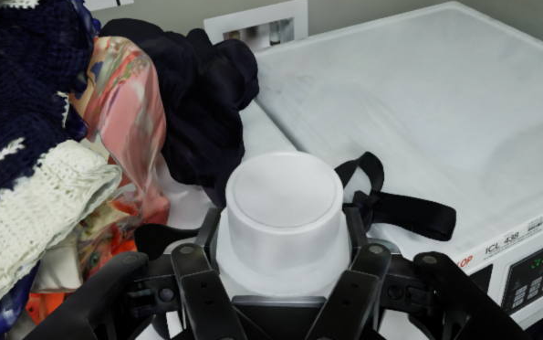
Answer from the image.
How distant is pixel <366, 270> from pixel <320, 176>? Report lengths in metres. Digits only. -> 0.043
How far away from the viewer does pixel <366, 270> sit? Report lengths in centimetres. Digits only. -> 14.6
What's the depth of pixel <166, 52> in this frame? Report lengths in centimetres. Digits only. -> 65.6
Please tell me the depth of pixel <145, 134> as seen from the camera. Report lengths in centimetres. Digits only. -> 55.8
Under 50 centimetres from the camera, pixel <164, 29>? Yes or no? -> no
